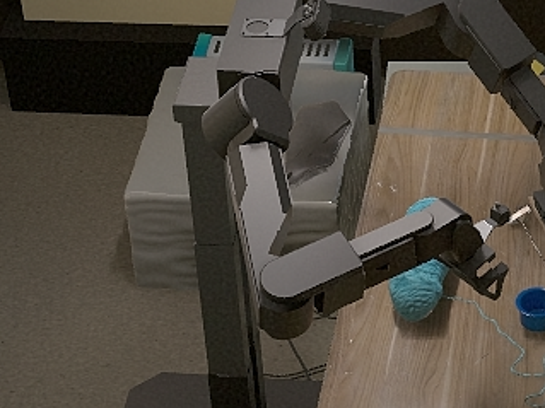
Q: How far away does pixel (357, 115) sit from the point where this was shot? (in feet) Round it. Don't use digits.
A: eighteen feet
Q: How far away does the blue bowl at (540, 318) sit from the point where this was shot? (in feet) Round it. Don't use digits.
A: thirteen feet
Q: How far away does pixel (79, 262) sit from the point where this was shot? (in feet) Round it. Don't use digits.
A: eighteen feet
Q: How far away does pixel (410, 195) sit from the point where this was shot? (in feet) Round it. Don't use digits.
A: fourteen feet
Q: How far away does pixel (270, 292) sit from the point where this was shot? (in feet) Round it. Don't use digits.
A: eleven feet
Q: How far away does pixel (226, 407) sit from the point where this was shot? (in feet) Round it. Don't use digits.
A: fourteen feet
